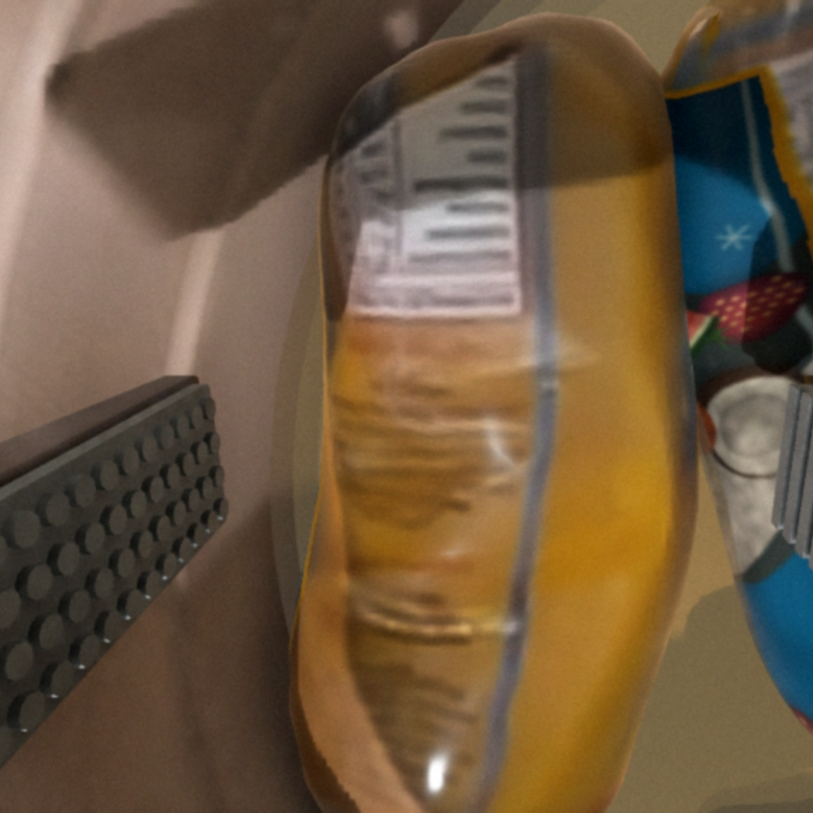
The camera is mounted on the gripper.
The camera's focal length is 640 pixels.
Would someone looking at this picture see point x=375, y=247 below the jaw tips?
Nope.
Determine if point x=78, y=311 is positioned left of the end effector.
Yep
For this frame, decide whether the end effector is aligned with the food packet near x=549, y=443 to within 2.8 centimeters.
Yep
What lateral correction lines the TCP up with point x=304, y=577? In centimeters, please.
That's 4.8 centimeters to the left.
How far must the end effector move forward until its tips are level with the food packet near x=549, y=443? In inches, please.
Around 0.7 inches to go.
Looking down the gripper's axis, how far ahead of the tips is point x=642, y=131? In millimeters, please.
30 millimeters more.
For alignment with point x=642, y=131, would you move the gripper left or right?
Right!
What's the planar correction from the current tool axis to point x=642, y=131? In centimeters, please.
The gripper should go 2.7 centimeters to the right and 4.9 centimeters up.
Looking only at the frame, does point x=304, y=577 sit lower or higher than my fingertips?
Point x=304, y=577 is lower in the frame.
